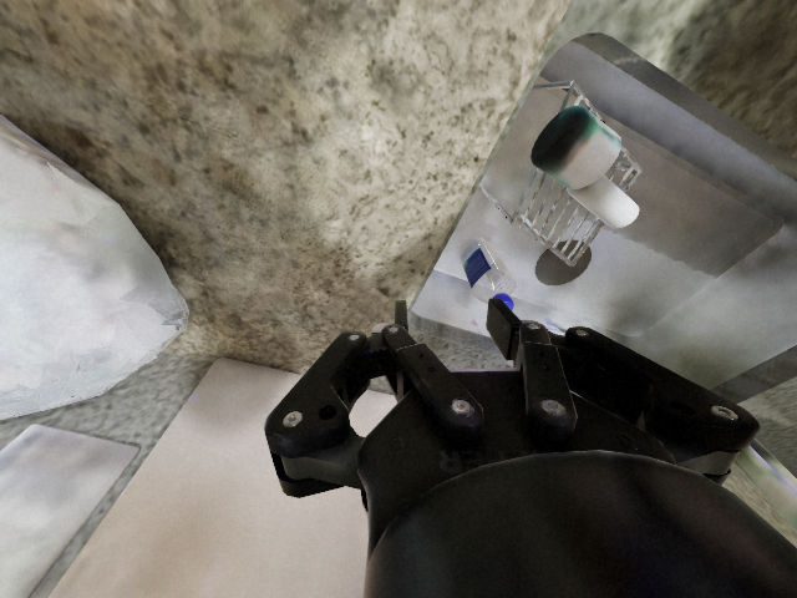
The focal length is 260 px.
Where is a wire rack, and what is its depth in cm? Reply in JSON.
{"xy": [546, 242], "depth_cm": 32.3}
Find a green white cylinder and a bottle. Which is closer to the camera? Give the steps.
Green white cylinder: at (588, 152), depth ≈ 21.7 cm
Bottle: at (477, 257), depth ≈ 46.1 cm
Comparison: 21.7 < 46.1
Answer: green white cylinder
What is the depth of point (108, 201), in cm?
25.1
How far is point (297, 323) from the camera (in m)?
0.362
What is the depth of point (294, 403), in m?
0.082
